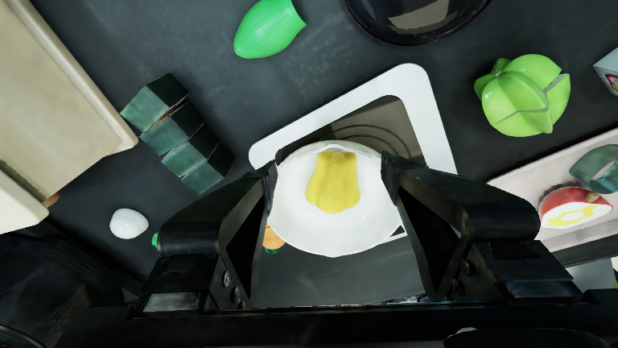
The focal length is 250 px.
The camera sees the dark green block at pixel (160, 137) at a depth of 205 millimetres.
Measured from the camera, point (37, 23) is 186 millimetres away.
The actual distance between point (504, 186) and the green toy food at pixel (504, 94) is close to 128 millimetres.
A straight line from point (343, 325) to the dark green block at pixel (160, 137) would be 205 millimetres long.
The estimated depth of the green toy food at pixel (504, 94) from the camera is 179 millimetres.
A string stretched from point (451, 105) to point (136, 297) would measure 476 millimetres.
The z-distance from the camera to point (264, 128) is 239 millimetres.
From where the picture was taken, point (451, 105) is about 220 millimetres away.
